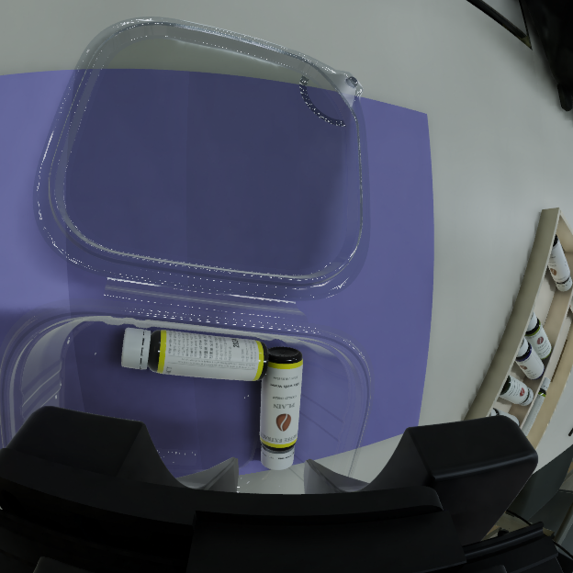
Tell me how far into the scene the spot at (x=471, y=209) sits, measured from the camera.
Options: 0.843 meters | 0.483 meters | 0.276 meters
0.276 meters
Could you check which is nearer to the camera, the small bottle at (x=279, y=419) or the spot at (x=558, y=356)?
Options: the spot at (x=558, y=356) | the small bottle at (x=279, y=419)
the small bottle at (x=279, y=419)
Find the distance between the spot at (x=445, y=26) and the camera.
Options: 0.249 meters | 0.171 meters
0.249 meters
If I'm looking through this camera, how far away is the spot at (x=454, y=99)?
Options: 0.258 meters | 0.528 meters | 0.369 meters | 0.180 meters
0.258 meters
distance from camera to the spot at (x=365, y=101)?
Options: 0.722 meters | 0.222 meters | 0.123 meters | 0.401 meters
0.222 meters
